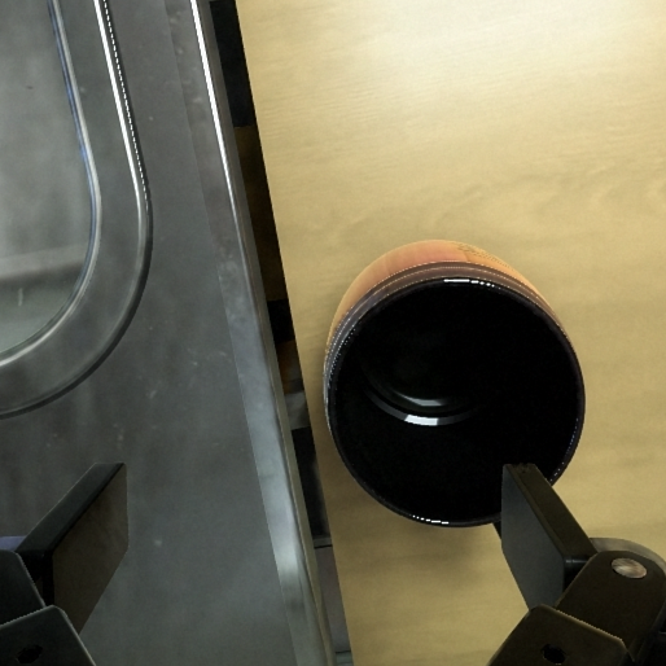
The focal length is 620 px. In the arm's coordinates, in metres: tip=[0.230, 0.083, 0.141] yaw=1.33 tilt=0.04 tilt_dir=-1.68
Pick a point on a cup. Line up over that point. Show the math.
Cup: pixel (450, 316)
Going straight down, the gripper lands at: (328, 403)
Offset right in the picture ≈ 0.054 m
Offset up in the picture ≈ 0.010 m
Picture right, in the arm's axes = (cos(yaw), sin(yaw)) = (cos(1.33), sin(1.33)) = (0.238, 0.971)
Picture up, in the arm's axes = (-sin(yaw), cos(yaw)) = (-0.971, 0.238)
Move = offset right * picture right + offset up * picture up = 0.054 * (0.238, 0.971) + 0.010 * (-0.971, 0.238) = (0.003, 0.055) m
New position = tip + move = (0.230, 0.083) + (0.003, 0.055) = (0.233, 0.138) m
Length of the move = sqrt(0.003^2 + 0.055^2) = 0.055 m
Lined up before the move (within 0.02 m)? 0.055 >= 0.02, so no
